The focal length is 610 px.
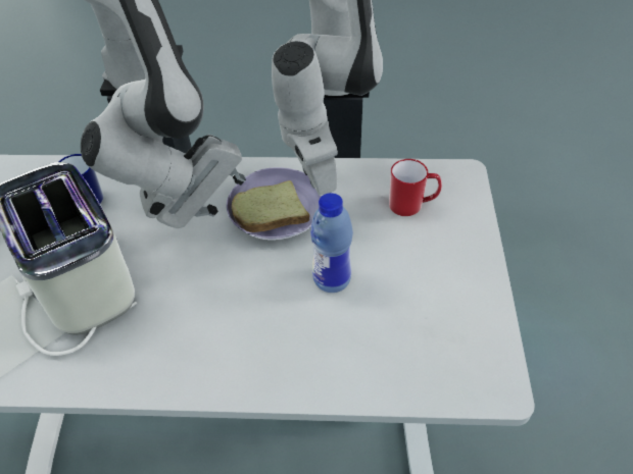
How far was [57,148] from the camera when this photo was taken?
2432 millimetres

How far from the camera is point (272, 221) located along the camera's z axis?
121.1cm

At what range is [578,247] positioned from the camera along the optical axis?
2045 mm

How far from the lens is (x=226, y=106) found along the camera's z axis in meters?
2.583

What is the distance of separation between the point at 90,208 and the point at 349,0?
556 mm

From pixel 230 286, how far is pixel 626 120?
200.9 cm

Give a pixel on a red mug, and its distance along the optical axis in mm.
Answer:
(407, 172), 1249 mm

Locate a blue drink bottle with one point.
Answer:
(338,277)

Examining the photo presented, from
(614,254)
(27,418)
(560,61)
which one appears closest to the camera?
(27,418)

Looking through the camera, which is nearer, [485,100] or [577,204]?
[577,204]

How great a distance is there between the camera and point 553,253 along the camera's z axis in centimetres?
203.0

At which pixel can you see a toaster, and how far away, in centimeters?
(99,292), 102.6 centimeters

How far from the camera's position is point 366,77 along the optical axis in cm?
106.8

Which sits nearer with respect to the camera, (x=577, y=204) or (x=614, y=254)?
(x=614, y=254)

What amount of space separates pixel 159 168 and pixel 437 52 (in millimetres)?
2087

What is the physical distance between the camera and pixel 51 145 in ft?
8.022

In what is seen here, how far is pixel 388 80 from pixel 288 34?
0.591m

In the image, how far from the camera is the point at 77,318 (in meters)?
1.040

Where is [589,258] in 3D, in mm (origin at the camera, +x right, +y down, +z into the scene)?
(898, 70, 2013)

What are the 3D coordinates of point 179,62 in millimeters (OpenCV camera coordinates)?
(-216, -274, 966)
